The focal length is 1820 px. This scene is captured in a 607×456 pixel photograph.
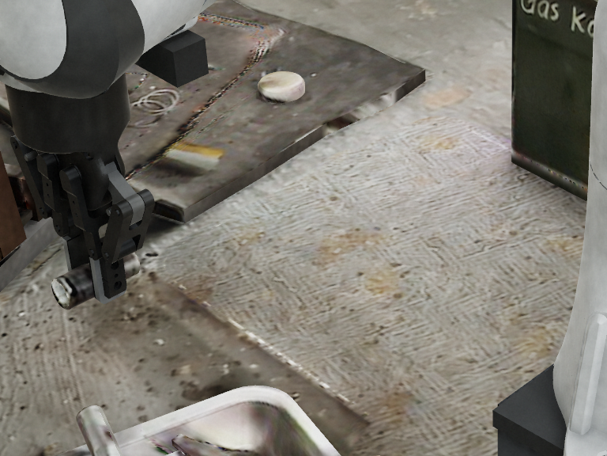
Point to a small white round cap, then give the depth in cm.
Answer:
(284, 89), 157.0 cm

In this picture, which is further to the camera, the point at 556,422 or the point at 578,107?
the point at 578,107

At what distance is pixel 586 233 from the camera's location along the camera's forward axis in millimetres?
887

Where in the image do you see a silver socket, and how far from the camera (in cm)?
[73, 287], 120.0 cm

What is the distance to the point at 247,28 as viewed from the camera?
1691 millimetres

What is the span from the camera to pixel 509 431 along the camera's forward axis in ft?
3.03

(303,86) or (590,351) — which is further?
(303,86)

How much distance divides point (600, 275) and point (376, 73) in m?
0.76

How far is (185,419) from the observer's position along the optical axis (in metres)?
1.20

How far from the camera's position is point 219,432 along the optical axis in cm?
120.7

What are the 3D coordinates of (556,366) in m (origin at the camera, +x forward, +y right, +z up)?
(0.945, 0.131, -0.072)

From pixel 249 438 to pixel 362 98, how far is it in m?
0.45

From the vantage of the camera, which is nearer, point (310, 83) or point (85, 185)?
point (85, 185)

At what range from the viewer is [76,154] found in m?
1.15

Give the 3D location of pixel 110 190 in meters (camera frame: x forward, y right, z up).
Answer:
(1.143, -0.121, 0.024)

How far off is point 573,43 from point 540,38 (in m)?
0.04

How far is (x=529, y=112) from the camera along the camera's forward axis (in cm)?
145.1

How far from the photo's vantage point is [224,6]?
1732 millimetres
